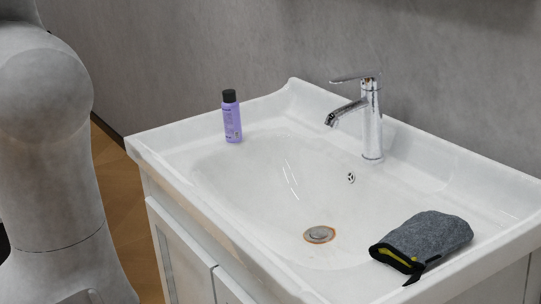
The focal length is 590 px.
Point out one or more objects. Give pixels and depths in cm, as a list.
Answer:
- dark gray cloth (424, 228): 91.8 cm
- purple shampoo bottle (234, 108): 133.1 cm
- tap lever (369, 79): 114.5 cm

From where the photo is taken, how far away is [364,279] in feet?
2.895

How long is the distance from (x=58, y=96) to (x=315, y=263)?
2.285 feet

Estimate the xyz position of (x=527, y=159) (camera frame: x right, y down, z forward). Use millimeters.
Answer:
(440, 13, 991)

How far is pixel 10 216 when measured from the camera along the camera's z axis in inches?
26.34

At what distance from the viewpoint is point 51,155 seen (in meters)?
0.614

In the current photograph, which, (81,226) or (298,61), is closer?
(81,226)

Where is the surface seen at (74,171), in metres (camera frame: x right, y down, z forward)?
(-0.212, 0.021, 0.660)

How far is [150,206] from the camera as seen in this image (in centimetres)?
133.6

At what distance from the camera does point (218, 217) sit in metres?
1.028

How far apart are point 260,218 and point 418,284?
21.05 inches

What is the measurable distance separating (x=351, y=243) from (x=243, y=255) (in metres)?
0.317

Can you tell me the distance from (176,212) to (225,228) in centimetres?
27.6

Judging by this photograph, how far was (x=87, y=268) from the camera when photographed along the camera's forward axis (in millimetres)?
710

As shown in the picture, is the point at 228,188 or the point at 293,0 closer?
the point at 228,188

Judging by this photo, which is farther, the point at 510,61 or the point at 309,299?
the point at 510,61

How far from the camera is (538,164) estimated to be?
97.4 cm

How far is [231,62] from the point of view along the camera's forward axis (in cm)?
184.3
